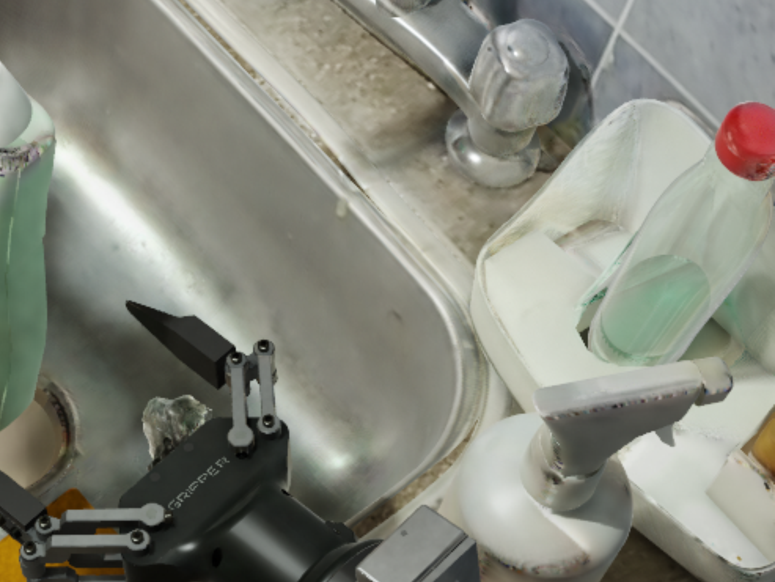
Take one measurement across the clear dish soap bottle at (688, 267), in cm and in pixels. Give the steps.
Real size ~ 5.4 cm
Edge pixels: (635, 235), (729, 292)
Size in the image = sqrt((729 - 635)**2 + (292 - 235)**2) = 110 px
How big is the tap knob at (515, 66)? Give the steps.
Real size ~ 5.5 cm
Edge pixels: (503, 25), (533, 125)
Size in the image = sqrt((533 - 503)**2 + (125 - 25)**2) = 104 px
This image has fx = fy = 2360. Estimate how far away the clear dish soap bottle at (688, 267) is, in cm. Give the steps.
Depth = focal length * real size / size in the image = 2360 * 5.4 / 110 = 115.9 cm
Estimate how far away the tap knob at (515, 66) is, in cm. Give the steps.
Depth = focal length * real size / size in the image = 2360 * 5.5 / 104 = 124.8 cm
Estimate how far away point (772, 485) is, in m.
1.127
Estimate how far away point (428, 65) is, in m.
1.268
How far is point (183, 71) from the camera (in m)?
1.332
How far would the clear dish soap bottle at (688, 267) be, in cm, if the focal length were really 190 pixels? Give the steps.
Depth = focal length * real size / size in the image = 190 * 5.4 / 110 = 9.3 cm
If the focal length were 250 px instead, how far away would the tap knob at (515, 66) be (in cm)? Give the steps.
Depth = focal length * real size / size in the image = 250 * 5.5 / 104 = 13.2 cm
